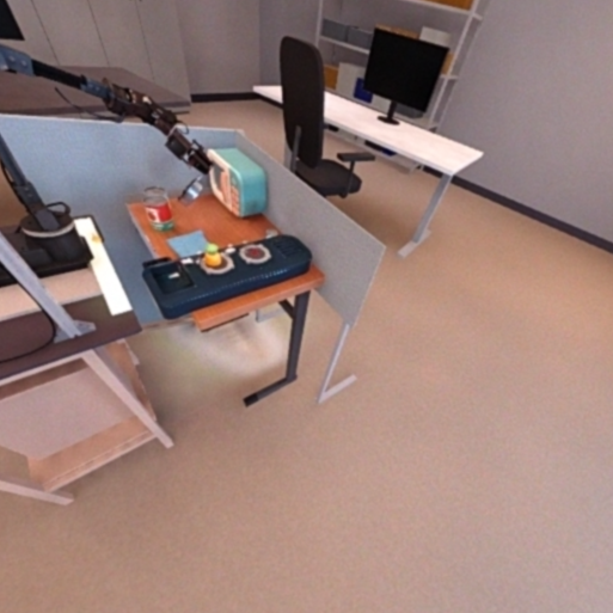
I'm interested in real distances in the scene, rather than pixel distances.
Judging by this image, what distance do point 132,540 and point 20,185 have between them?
3.511 ft

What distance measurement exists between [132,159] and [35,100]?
970 mm

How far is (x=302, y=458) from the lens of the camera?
3.605 feet

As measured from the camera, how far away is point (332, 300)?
2.864 ft

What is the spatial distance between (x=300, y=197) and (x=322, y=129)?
1.04 metres

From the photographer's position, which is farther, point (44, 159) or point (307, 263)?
point (44, 159)

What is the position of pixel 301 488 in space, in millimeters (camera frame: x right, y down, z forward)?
(-10, 747, 1018)

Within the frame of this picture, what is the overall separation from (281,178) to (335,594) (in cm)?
138.7

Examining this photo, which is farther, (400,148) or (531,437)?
(400,148)

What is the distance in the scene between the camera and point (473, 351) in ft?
5.39

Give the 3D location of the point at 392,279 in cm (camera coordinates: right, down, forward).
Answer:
(69.9, -20.1, 208.3)

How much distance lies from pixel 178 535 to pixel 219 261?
3.145ft

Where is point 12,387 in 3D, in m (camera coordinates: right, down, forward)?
(-0.725, 0.210, 0.703)

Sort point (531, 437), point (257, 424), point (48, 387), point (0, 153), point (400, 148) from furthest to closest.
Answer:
point (400, 148)
point (531, 437)
point (257, 424)
point (48, 387)
point (0, 153)

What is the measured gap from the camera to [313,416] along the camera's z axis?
1.24 m

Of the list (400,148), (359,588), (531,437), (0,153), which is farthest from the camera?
(400,148)

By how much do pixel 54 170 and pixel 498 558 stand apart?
2.08 metres

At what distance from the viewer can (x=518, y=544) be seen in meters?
0.93

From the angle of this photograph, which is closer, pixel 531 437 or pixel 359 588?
pixel 359 588

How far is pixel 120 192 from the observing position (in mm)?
1042

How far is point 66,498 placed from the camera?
906 millimetres

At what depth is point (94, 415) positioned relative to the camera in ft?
2.90

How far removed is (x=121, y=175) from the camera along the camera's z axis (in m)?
1.01
